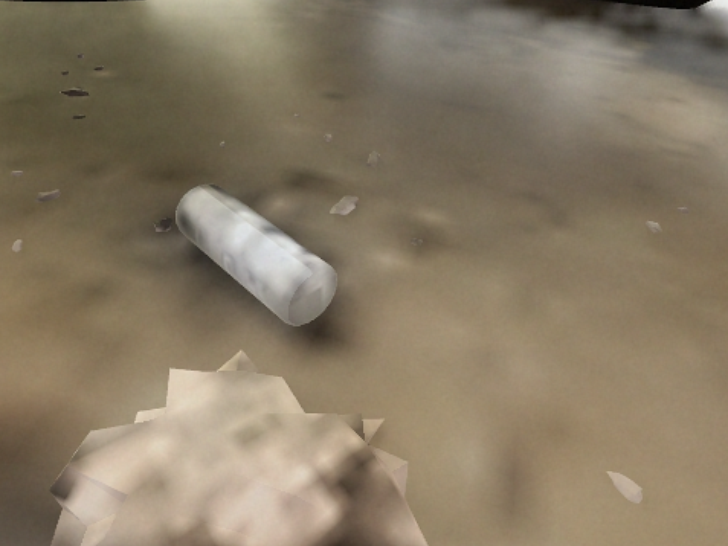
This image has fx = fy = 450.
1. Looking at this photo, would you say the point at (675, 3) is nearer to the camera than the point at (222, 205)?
no
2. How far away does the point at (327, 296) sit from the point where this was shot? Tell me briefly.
Somewhere near 3.1 in.
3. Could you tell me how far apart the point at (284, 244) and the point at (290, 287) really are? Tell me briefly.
Roughly 0.4 in.
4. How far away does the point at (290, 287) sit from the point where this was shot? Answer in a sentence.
That's 2.8 in.
